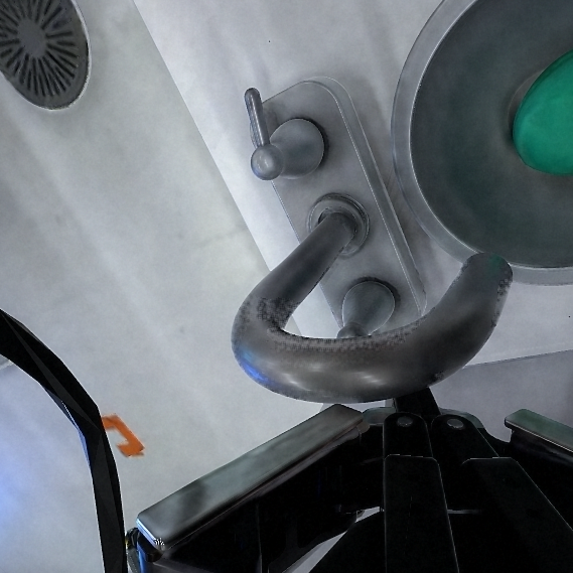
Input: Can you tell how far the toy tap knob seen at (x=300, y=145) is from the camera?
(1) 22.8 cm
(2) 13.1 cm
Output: 1
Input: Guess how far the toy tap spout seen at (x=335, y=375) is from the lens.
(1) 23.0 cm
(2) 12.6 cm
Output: 2
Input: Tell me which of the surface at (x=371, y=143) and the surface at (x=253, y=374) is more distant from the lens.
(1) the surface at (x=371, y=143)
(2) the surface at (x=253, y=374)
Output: 1
